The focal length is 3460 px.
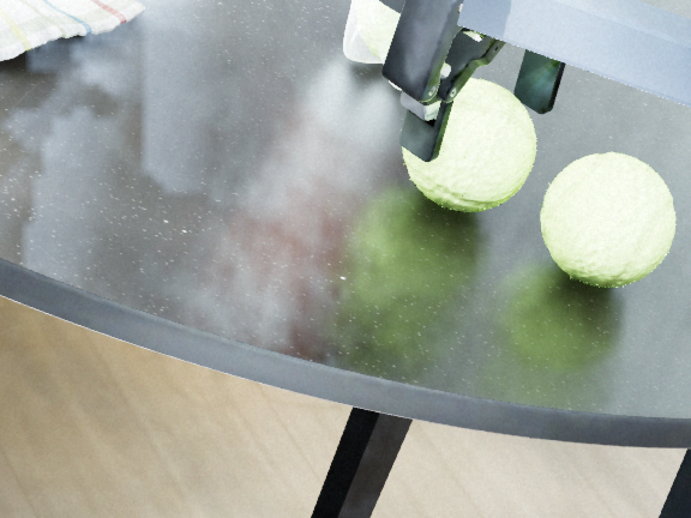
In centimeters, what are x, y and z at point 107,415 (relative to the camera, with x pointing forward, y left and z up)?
(302.0, 20.8, -13.7)

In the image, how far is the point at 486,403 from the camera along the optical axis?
1.618 m

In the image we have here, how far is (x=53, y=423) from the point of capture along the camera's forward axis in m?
2.976

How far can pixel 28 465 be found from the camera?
290.3 centimetres

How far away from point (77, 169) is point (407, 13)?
0.176 m

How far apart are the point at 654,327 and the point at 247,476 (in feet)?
4.262

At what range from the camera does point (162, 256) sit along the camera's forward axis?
162.5cm

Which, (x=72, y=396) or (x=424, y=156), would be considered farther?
(x=72, y=396)

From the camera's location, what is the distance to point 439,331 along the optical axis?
1661 mm

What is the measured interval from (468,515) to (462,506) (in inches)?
0.49

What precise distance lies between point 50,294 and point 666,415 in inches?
12.25

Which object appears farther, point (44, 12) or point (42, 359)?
point (42, 359)

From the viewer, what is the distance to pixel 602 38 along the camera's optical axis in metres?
1.006

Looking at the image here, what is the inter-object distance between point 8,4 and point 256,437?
1.355m

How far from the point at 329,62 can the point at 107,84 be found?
16.9cm

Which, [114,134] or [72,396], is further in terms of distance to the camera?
[72,396]

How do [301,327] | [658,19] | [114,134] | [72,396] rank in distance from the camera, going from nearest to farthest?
1. [658,19]
2. [301,327]
3. [114,134]
4. [72,396]

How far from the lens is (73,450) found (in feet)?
9.680

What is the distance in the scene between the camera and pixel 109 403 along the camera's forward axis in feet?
9.972

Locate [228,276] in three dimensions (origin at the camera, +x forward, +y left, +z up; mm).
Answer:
(1632, 55, -8)

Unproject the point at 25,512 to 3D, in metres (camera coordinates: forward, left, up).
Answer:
(2.840, 0.262, -0.208)

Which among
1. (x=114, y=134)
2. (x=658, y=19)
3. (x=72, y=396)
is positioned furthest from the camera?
(x=72, y=396)

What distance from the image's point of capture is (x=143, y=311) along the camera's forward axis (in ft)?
5.159
